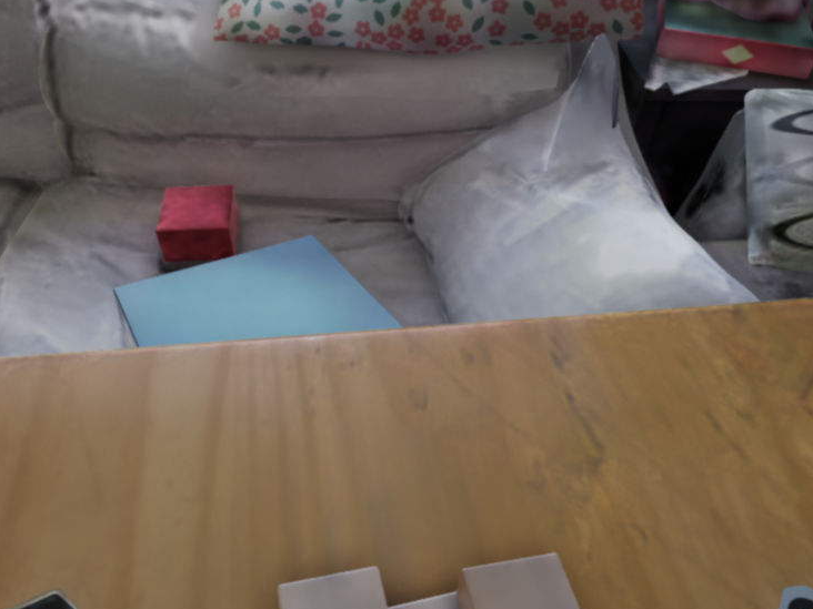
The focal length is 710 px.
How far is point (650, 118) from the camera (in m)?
1.301
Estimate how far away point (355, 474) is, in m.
0.224
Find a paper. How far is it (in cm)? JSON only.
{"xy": [691, 72], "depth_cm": 128.4}
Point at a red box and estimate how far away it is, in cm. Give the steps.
Location: (186, 217)
Edge pixels: (157, 225), (238, 221)
Apparent span = sqrt((238 - 157)^2 + (225 - 221)^2) = 81 px
True span: about 14.1 cm
Depth = focal length * true span / apparent span = 710 * 14.1 / 81 = 123.6 cm
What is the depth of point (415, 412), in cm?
24.2
